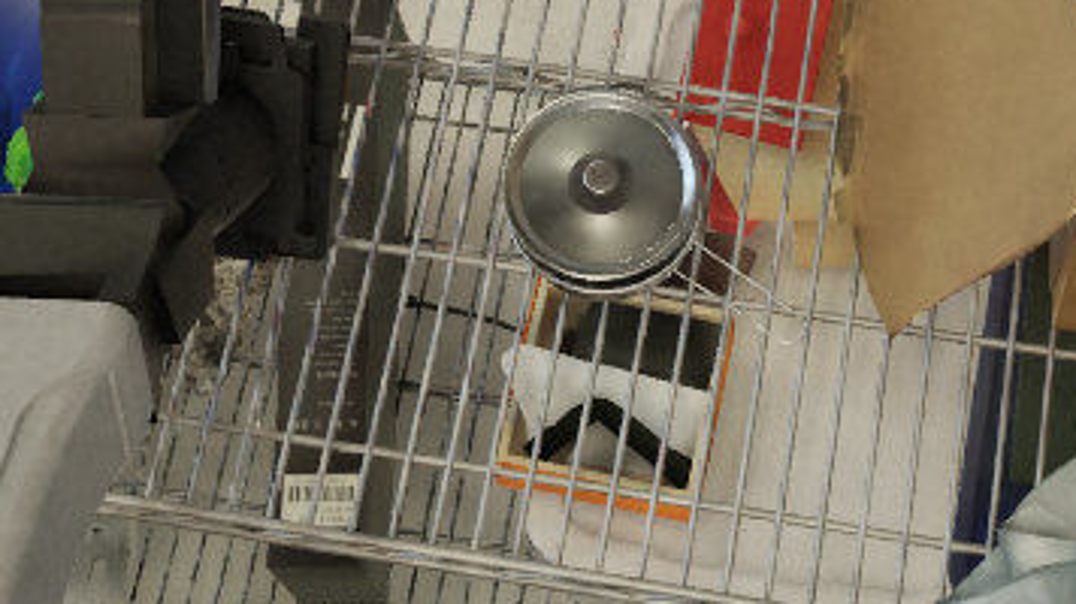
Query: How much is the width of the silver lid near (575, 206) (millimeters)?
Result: 98
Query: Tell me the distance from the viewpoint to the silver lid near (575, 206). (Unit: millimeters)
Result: 1113
